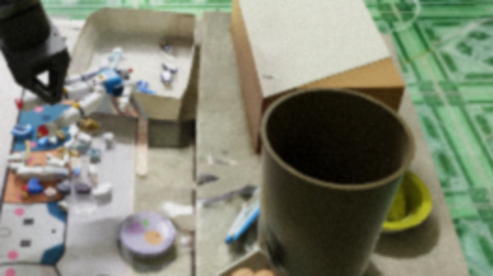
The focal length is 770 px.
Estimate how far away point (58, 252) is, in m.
0.902
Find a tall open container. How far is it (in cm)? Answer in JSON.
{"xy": [355, 166], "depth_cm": 84.3}
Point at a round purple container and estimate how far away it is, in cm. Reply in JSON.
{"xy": [150, 243], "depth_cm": 89.7}
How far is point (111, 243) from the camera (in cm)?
91.3
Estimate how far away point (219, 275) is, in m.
0.817
